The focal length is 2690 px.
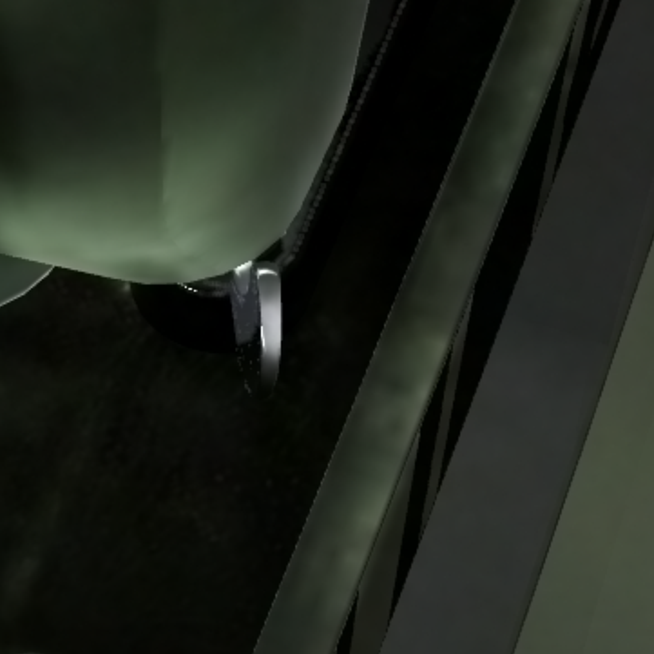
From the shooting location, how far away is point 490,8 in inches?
32.12

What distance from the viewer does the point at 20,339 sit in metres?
0.735

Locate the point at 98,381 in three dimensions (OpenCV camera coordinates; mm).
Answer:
(-62, 15, 729)

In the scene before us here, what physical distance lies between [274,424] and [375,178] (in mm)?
90

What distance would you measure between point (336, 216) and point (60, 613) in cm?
14.1

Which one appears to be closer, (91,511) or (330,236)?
(91,511)

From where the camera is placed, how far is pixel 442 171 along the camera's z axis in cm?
77.8

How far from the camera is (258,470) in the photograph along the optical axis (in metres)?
0.716

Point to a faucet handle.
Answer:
[254, 357]

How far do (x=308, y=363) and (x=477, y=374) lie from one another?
0.046m

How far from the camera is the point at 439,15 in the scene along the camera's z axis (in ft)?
2.667

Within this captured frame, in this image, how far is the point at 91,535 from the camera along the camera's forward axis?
701mm

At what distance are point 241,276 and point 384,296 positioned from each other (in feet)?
0.305

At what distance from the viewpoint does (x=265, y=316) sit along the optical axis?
0.611 m

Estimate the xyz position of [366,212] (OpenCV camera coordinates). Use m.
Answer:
(0.011, -0.033, 0.768)

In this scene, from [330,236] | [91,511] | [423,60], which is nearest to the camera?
[91,511]

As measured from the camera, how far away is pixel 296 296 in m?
0.734

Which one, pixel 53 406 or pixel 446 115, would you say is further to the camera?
pixel 446 115
